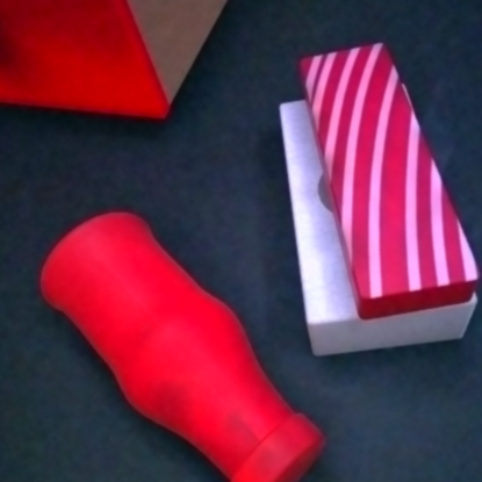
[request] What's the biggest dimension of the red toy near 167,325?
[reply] The estimate for the length of the red toy near 167,325 is 7.5 centimeters.
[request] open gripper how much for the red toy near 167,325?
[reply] To grasp the red toy near 167,325, the gripper must open about 2.9 centimeters.
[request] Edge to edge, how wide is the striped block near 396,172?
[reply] From the image, the width of the striped block near 396,172 is estimated at 2.5 centimeters.
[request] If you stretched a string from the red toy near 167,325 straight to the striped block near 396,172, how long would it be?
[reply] From the red toy near 167,325 to the striped block near 396,172 it is 6.0 centimeters.
